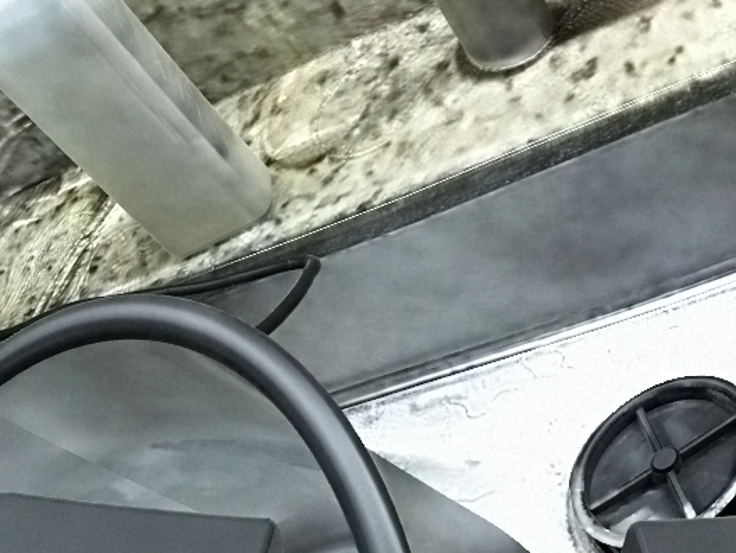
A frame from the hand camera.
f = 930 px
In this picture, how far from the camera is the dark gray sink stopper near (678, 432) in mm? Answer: 450 mm
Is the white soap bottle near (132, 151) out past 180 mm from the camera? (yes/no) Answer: yes
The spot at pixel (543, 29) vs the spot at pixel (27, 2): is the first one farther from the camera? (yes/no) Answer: yes
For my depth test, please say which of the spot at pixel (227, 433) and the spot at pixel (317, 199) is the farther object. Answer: the spot at pixel (317, 199)
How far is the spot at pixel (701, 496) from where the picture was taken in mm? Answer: 426 mm
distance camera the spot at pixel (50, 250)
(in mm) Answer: 544 mm
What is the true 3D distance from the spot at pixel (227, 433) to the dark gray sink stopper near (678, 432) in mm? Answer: 275 mm
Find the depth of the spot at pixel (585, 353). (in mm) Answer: 512 mm
